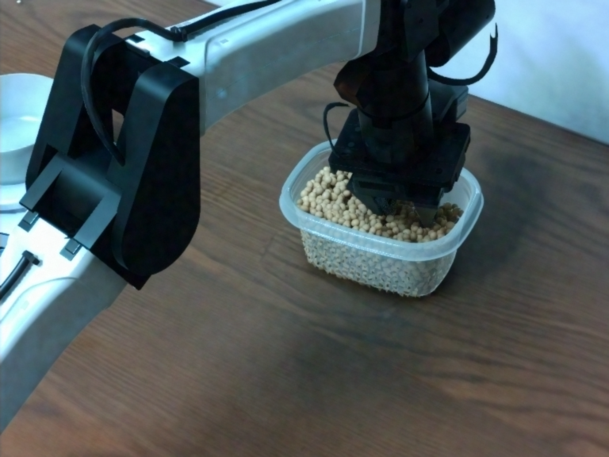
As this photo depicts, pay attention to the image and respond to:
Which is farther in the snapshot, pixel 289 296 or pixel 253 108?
pixel 253 108

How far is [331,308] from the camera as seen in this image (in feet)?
3.36

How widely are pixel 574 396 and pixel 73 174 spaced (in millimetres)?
438

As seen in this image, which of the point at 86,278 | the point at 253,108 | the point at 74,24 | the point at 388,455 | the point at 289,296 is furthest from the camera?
the point at 74,24

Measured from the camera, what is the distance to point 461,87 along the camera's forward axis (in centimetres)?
101.7

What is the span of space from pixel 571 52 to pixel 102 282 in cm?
58.4

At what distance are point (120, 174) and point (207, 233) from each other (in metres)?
0.40

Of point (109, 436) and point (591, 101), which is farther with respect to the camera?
point (591, 101)

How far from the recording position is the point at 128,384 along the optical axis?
972 mm

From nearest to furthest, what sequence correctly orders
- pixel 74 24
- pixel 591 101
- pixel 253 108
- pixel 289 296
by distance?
pixel 289 296 < pixel 591 101 < pixel 253 108 < pixel 74 24

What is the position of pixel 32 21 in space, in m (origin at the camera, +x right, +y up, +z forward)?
(-0.307, 0.234, 1.378)

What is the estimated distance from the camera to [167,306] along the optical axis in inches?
40.71

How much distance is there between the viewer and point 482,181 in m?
1.14

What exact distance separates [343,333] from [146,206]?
335 millimetres

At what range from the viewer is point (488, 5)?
0.94 m

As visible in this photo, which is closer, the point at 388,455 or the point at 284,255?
the point at 388,455

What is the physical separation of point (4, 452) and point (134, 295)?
0.601 feet

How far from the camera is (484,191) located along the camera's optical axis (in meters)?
1.12

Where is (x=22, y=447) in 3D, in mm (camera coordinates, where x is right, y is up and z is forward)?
(-215, -167, 930)

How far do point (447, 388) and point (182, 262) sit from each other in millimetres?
267

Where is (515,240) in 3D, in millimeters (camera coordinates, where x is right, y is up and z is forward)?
(185, -11, 1074)

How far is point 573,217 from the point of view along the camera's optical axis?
3.585 ft

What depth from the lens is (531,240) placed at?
1074mm
